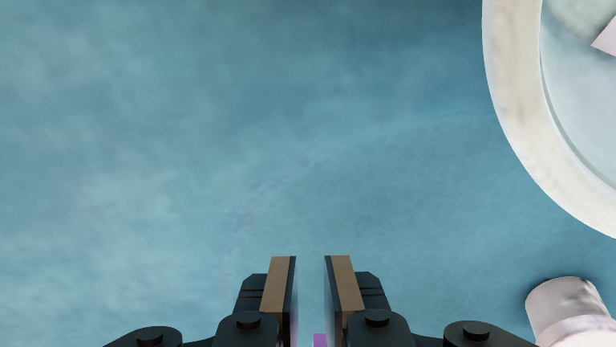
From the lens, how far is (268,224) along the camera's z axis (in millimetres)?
354

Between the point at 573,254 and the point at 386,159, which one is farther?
the point at 573,254

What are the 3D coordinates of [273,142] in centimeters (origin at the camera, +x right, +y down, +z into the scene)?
(-1.9, -1.7, 31.3)

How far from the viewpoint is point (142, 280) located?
386 millimetres

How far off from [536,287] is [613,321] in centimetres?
5.0

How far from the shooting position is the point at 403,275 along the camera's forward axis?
0.386 metres

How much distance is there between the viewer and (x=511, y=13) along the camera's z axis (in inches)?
6.59

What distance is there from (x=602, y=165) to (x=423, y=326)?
0.231 meters

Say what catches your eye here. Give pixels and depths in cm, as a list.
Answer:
- small white jar (548, 308): 37.7 cm

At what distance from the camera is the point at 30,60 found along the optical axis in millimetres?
279

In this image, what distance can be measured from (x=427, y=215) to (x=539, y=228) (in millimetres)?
73

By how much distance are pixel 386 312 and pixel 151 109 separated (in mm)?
216

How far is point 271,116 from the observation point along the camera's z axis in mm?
303

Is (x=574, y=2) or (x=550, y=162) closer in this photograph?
(x=550, y=162)

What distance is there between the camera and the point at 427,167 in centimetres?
32.6

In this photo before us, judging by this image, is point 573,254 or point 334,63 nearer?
point 334,63

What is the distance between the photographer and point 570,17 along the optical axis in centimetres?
26.5

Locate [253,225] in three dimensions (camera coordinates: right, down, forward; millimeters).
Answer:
(-34, 32, 354)
